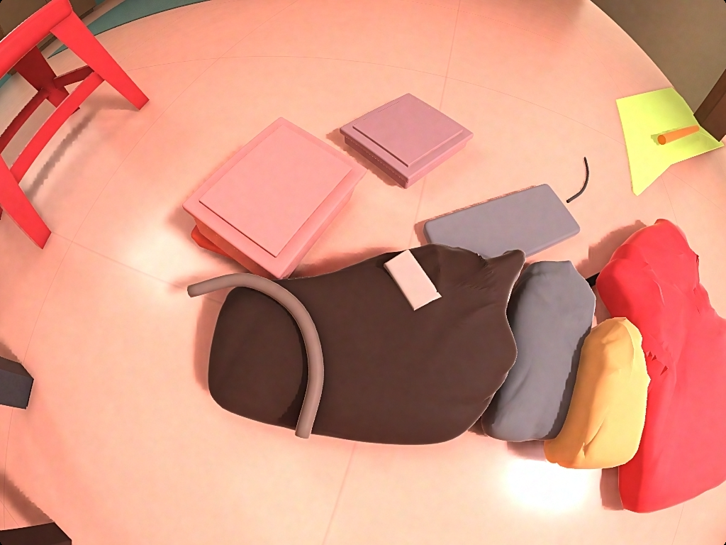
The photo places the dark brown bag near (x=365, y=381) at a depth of 0.17 meters.
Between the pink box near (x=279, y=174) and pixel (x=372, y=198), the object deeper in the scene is pixel (x=372, y=198).
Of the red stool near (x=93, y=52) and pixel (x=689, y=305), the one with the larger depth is the red stool near (x=93, y=52).
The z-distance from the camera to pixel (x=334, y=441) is 0.20 meters.
